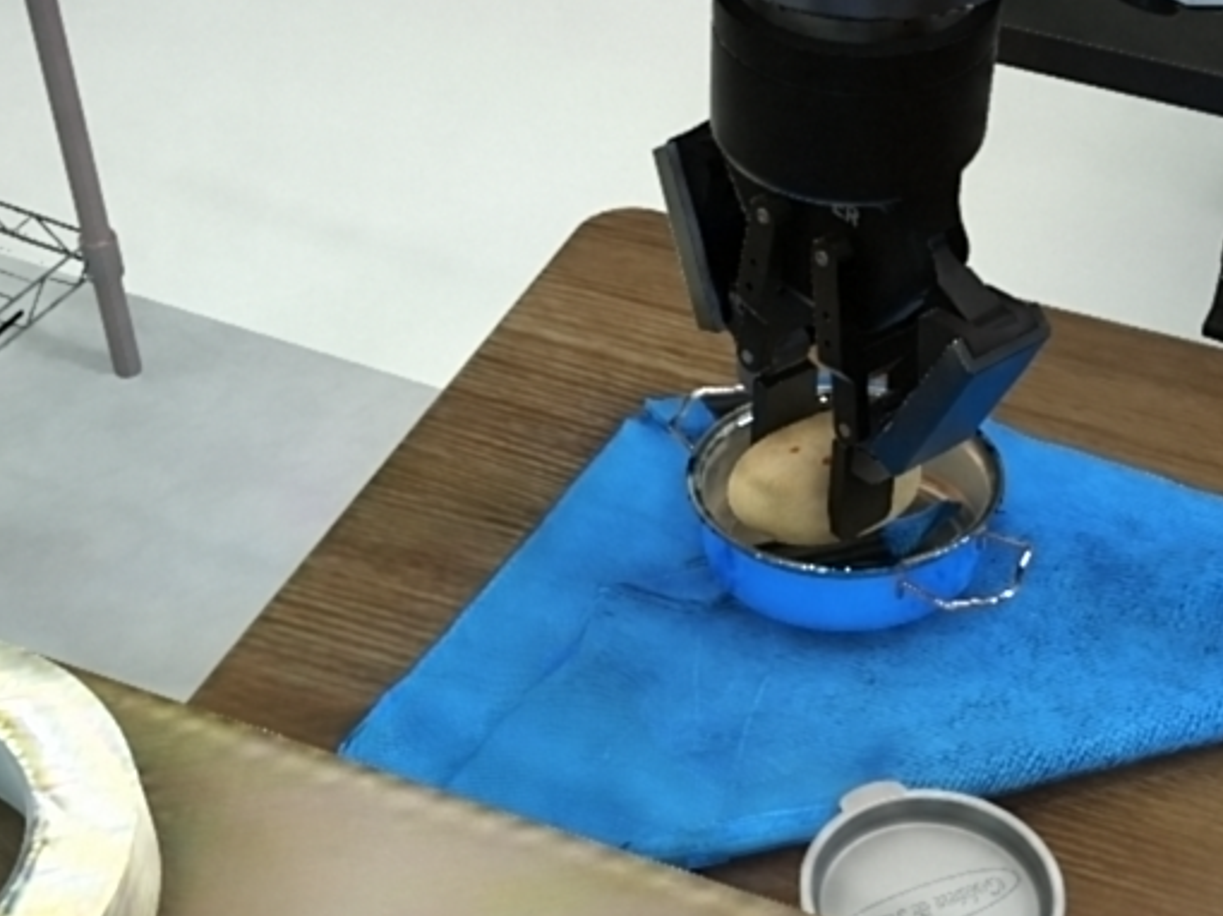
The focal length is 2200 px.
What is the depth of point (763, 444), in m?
0.67
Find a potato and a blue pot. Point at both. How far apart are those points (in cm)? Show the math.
Potato: pixel (797, 468), depth ≈ 65.7 cm
Blue pot: pixel (871, 595), depth ≈ 65.6 cm
Difference in the image plane ≈ 4.4 cm
Depth difference = 65.7 - 65.6 = 0.1 cm
Straight-line distance = √(difference in the image plane² + depth difference²) = √(4.4² + 0.1²) = 4.4 cm
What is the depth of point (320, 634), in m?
0.69
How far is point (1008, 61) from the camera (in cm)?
83.6
